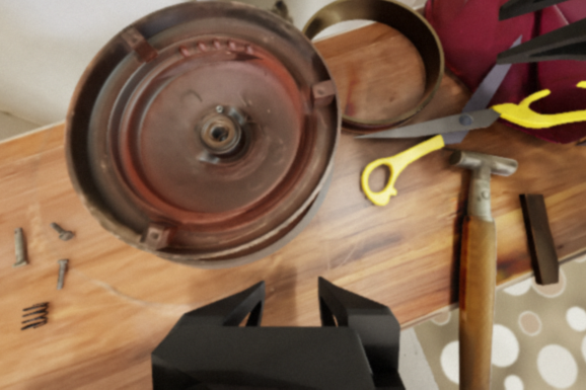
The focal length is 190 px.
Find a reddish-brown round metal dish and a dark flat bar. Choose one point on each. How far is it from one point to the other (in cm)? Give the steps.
Reddish-brown round metal dish: pixel (203, 204), depth ≈ 18.3 cm
Dark flat bar: pixel (550, 275), depth ≈ 20.4 cm
Gap across the image ≈ 37.1 cm
Depth gap = 20.4 - 18.3 = 2.1 cm
Distance = sqrt(gap across the image^2 + depth gap^2) = sqrt(37.1^2 + 2.1^2) = 37.2 cm
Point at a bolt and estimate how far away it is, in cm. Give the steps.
Pixel: (19, 235)
Edges: (20, 227), (20, 267)
Size in the image = 267 - 227 = 40 px
Actual size ≈ 4.6 cm
Depth = focal length * actual size / size in the image = 190 * 4.6 / 40 = 21.8 cm
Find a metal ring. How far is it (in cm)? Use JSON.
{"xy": [412, 21], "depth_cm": 24.5}
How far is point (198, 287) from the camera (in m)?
0.21
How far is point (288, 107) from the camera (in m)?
0.20
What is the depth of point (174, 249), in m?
0.15
